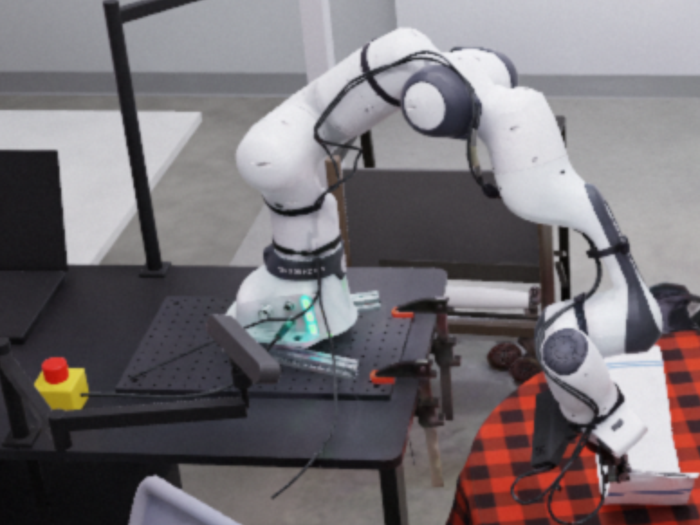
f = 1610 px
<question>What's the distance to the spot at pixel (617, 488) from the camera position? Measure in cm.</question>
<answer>253</answer>
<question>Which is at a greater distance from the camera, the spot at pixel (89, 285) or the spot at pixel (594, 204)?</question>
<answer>spot at pixel (89, 285)</answer>
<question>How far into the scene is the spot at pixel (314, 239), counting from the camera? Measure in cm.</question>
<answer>260</answer>
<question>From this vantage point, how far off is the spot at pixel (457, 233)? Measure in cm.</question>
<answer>382</answer>
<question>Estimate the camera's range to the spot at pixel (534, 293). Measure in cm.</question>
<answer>383</answer>
